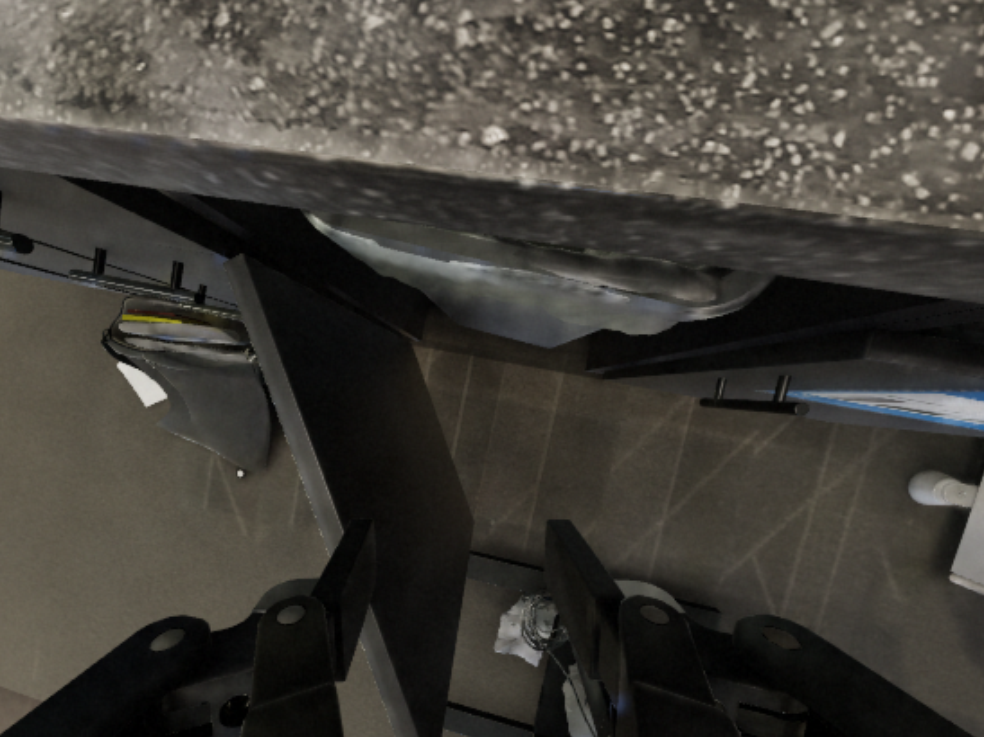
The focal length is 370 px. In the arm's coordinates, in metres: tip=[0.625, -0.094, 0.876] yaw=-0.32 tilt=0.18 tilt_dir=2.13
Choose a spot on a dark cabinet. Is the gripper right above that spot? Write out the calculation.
Dark cabinet: pixel (959, 372)
Going straight down, the gripper lands at: (491, 408)
Error right in the picture: about 0.298 m
Error up in the picture: about 0.059 m
Picture right, in the arm's axes = (cos(yaw), sin(yaw)) = (cos(-0.32), sin(-0.32)) = (0.949, -0.315)
Picture up, in the arm's axes = (-sin(yaw), cos(yaw)) = (0.315, 0.949)
Move = error right * picture right + error up * picture up = 0.298 * (0.949, -0.315) + 0.059 * (0.315, 0.949) = (0.301, -0.038) m
Goal = tip + move = (0.625, -0.094) + (0.301, -0.038) = (0.926, -0.132) m
Length of the move = sqrt(0.301^2 + (-0.038)^2) = 0.303 m
Lined up (within 0.02 m)? 0.303 >= 0.02, so no
